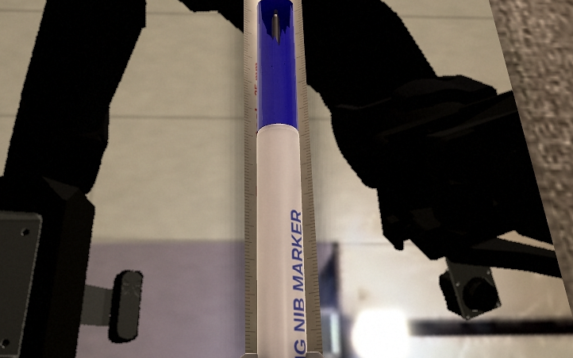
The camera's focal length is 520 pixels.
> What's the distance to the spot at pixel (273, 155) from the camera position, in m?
around 0.120 metres
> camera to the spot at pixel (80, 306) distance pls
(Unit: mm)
around 149 millimetres
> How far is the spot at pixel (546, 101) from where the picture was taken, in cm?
around 18.9 centimetres
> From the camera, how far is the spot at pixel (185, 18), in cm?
around 19.0 centimetres
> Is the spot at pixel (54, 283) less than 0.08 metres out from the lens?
nope
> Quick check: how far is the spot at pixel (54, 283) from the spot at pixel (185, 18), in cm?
around 10.1 centimetres
